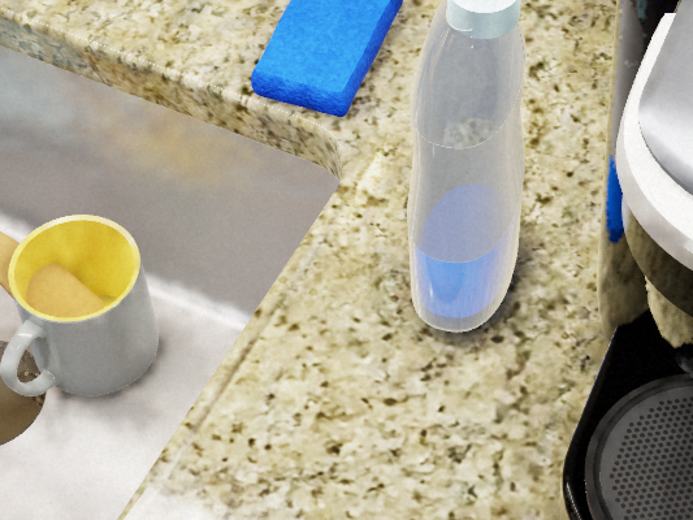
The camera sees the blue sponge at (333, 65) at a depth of 1065 millimetres.
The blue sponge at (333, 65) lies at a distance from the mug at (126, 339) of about 253 millimetres.
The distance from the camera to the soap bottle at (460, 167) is 854 millimetres.
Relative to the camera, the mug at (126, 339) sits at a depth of 1191 millimetres.
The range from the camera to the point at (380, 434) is 935 millimetres.
